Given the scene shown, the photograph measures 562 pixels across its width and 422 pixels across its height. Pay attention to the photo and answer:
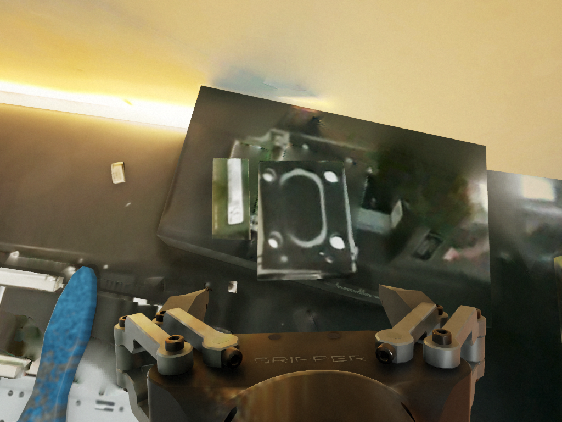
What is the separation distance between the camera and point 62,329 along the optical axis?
0.960ft

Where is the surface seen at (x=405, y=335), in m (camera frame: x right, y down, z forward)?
(0.038, 0.037, 0.120)

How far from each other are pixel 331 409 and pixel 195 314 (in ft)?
0.39

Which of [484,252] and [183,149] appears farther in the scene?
[183,149]

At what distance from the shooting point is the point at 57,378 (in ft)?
0.93

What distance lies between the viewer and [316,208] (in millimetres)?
299

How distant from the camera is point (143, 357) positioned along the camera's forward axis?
0.15 metres

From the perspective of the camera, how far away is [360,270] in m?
0.29

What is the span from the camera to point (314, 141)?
32.2 cm

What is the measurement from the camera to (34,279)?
31.2cm

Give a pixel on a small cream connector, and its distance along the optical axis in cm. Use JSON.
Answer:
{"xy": [116, 178], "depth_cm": 35.1}

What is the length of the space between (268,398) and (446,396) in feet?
0.17

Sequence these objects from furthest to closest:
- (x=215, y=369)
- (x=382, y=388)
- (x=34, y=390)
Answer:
(x=34, y=390), (x=215, y=369), (x=382, y=388)

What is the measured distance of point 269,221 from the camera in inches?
11.66

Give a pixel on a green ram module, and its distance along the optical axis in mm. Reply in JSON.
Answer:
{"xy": [232, 184], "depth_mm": 308}

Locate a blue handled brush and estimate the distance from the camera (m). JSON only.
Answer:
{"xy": [62, 331], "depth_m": 0.292}

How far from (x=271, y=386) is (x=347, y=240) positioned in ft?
0.69

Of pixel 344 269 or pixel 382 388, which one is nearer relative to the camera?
pixel 382 388

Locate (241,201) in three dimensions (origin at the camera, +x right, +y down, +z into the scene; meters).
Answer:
(-0.030, -0.007, 0.304)

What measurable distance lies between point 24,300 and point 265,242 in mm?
197

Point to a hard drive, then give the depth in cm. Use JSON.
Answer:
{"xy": [310, 211], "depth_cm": 29.9}
